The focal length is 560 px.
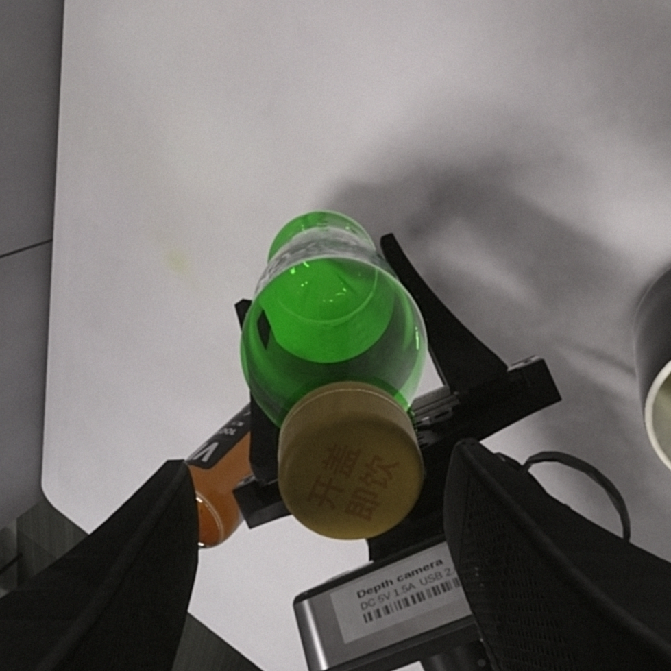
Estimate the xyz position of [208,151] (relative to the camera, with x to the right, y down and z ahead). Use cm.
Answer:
(-8.7, -12.6, 38.6)

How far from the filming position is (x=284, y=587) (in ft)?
1.86

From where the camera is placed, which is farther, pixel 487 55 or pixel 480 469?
pixel 487 55

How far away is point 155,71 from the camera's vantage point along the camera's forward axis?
378 millimetres

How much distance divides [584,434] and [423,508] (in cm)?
17.7

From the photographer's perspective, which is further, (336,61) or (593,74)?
(336,61)

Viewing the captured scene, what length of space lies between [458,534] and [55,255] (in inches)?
19.61

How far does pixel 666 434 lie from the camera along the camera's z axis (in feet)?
0.84

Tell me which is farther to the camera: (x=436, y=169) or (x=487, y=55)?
(x=436, y=169)

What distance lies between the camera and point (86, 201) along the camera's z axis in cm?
46.0

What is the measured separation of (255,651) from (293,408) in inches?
25.01

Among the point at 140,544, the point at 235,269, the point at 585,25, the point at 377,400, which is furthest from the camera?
the point at 235,269

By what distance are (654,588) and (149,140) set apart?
0.42 meters

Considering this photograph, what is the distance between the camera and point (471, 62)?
0.29 m

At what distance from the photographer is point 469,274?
0.34 metres

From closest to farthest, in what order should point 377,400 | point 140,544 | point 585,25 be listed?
point 140,544, point 377,400, point 585,25

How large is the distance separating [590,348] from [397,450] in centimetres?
25.1

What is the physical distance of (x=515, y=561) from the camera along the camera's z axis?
83mm

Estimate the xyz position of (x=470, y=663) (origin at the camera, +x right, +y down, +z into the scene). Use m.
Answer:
(0.053, 0.130, 0.221)

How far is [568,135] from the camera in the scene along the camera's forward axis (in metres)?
0.28

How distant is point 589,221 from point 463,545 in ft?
0.79

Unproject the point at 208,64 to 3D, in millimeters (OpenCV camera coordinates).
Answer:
(-81, -172, 357)

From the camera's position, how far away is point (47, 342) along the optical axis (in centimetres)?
57.8
